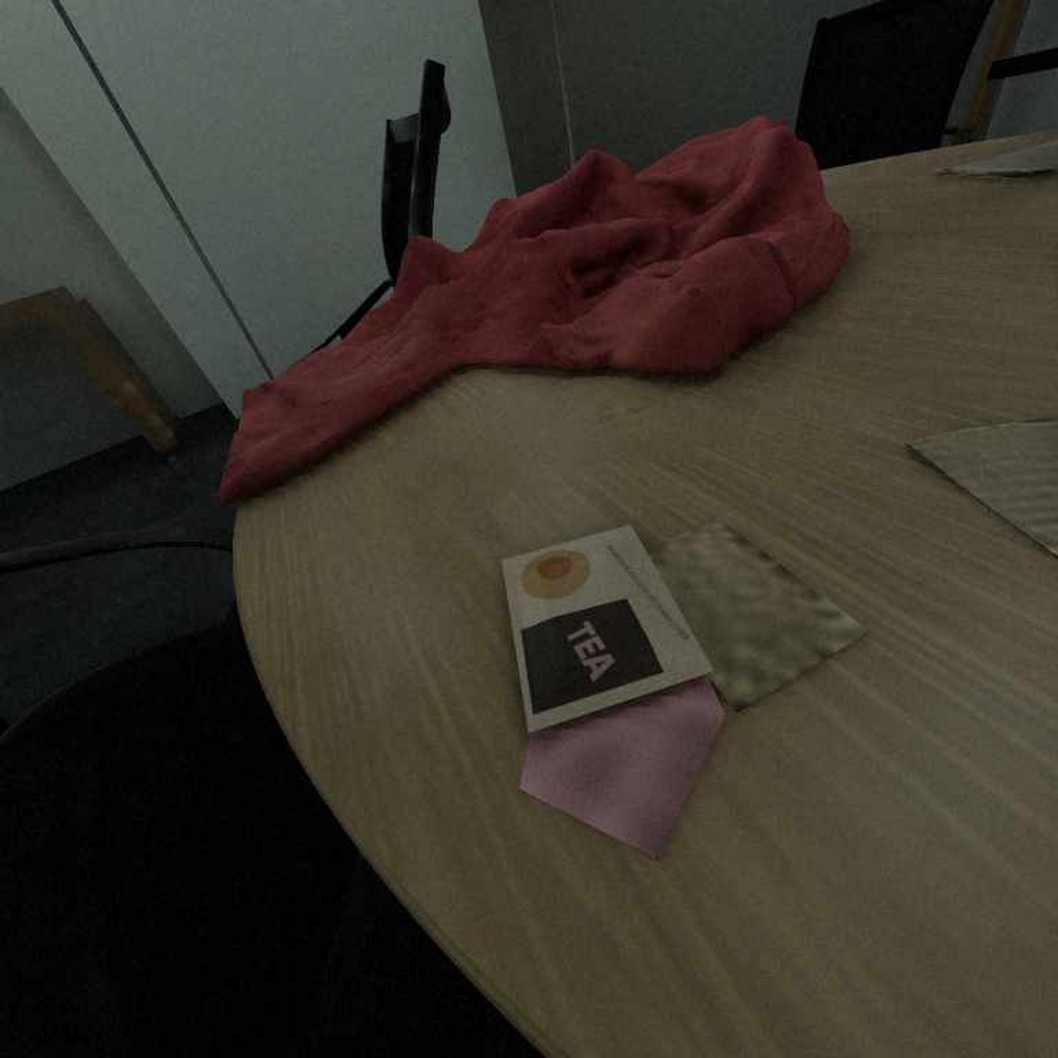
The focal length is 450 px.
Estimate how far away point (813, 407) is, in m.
0.206
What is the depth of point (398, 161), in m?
0.866
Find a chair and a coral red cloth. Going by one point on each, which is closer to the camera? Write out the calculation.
Chair: pixel (416, 196), depth ≈ 59.3 cm
Coral red cloth: pixel (631, 301), depth ≈ 28.8 cm
Depths: 28.8 < 59.3
Closer: coral red cloth
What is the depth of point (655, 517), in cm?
17.5
